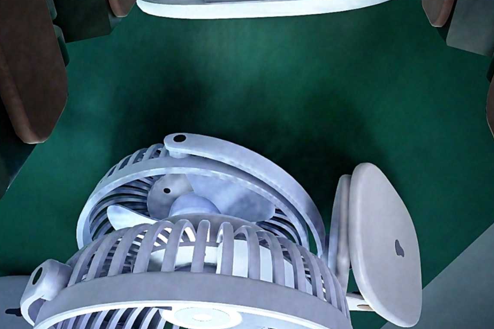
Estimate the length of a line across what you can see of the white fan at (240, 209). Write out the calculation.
Actual span ~ 18.6 cm
Edges: (103, 177), (419, 252)
Span in pixels = sqrt((419 - 103)**2 + (252 - 177)**2) = 325 px
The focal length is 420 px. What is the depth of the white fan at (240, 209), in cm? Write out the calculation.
Depth = focal length * actual span / span in pixels = 420 * 18.6 / 325 = 24.0 cm
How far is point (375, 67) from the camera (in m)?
0.239
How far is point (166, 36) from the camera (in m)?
0.232
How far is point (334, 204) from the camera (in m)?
0.223
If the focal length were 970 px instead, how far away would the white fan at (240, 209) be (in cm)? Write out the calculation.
Depth = focal length * actual span / span in pixels = 970 * 18.6 / 325 = 55.5 cm
